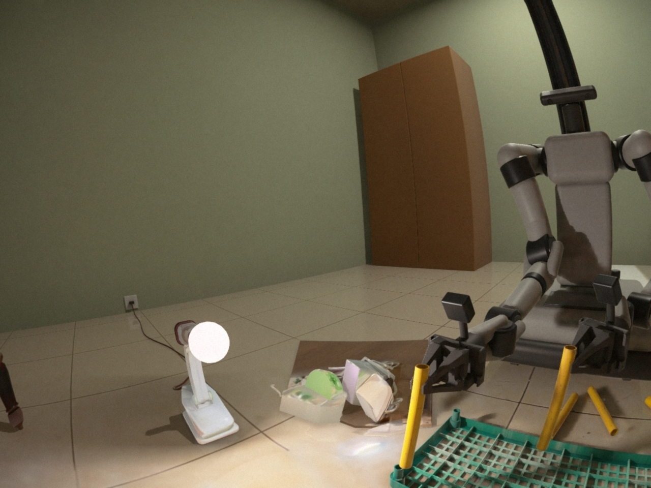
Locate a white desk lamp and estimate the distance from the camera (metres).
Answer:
(205, 345), 0.437 metres

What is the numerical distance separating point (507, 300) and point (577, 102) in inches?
24.23

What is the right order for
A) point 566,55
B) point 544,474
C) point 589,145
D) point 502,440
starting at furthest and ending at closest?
1. point 566,55
2. point 589,145
3. point 502,440
4. point 544,474

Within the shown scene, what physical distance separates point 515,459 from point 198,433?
0.627m

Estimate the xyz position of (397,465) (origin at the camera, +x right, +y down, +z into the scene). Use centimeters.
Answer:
(11.5, 35.6, 40.1)

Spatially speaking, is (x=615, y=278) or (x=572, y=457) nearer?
(x=615, y=278)

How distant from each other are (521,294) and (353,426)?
0.442 metres

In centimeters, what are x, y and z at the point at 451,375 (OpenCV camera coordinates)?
(18.4, 19.2, 40.0)

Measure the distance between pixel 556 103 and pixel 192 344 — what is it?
104.3 centimetres

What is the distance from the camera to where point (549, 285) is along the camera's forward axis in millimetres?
576

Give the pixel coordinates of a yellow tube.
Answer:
[552,422]

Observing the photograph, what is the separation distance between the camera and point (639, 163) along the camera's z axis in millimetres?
433

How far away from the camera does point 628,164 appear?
49.9 centimetres

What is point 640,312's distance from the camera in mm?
337

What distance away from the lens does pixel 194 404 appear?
1.895ft

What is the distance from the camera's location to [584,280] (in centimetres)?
62.8

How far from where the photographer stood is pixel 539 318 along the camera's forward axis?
23.92 inches

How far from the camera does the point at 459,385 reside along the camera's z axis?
39.3cm

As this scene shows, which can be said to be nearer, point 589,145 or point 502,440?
point 502,440
